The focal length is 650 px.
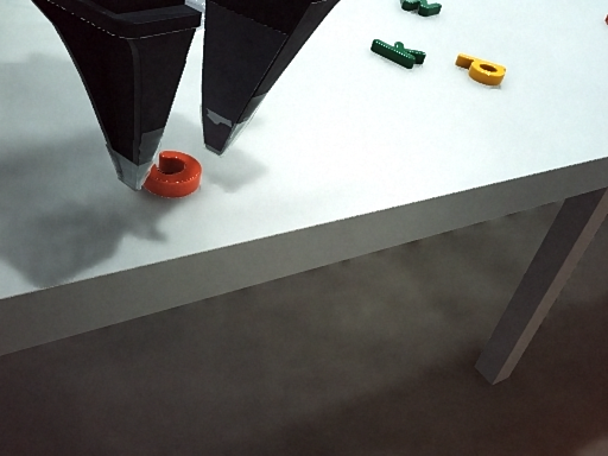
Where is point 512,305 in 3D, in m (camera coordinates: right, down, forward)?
(0.372, 0.139, 1.157)

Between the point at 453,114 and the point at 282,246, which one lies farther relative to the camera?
the point at 453,114

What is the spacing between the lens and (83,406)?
102.1 centimetres

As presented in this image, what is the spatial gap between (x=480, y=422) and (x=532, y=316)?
8.39 inches

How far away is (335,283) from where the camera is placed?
1379 millimetres

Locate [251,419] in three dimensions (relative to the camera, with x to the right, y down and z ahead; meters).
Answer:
(-0.087, 0.315, 1.065)

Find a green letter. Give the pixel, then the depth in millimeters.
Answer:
(410, 58), 399 millimeters

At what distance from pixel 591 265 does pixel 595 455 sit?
1.997ft

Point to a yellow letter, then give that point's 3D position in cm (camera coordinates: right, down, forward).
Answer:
[489,73], at (11.7, -9.7, 40.7)

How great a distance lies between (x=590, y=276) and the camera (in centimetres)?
159.7

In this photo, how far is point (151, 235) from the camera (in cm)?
22.9

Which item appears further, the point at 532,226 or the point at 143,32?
the point at 532,226

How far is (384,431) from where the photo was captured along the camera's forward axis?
110.1cm

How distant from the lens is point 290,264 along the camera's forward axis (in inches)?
10.27

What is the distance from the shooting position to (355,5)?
48.3 centimetres

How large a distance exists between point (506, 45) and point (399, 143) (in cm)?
21.0

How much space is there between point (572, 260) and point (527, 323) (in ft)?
0.467

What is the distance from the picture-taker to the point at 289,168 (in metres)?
0.283

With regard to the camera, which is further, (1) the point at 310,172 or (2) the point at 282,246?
(1) the point at 310,172
